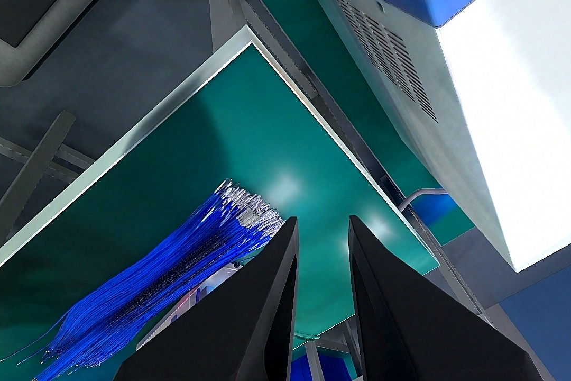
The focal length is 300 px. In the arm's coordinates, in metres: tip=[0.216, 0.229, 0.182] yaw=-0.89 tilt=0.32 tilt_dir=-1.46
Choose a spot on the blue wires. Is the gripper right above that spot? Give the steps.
Blue wires: pixel (216, 205)
Going straight down, the gripper lands at: (267, 77)
Offset right in the image ≈ -0.067 m
Offset up in the image ≈ -0.110 m
Image right, in the arm's axes = (cos(yaw), sin(yaw)) = (cos(-0.89), sin(-0.89)) = (0.629, -0.777)
Image up, in the arm's axes = (-sin(yaw), cos(yaw)) = (0.777, 0.629)
Move = offset right × image right + offset up × image up = -0.067 × (0.629, -0.777) + (-0.110) × (0.777, 0.629) = (-0.128, -0.017) m
Target = tip + move = (0.216, 0.229) + (-0.128, -0.017) = (0.088, 0.212) m
Length of the move = √((-0.128)² + (-0.017)²) = 0.129 m
Lined up (within 0.02 m)? 0.129 ≥ 0.02, so no
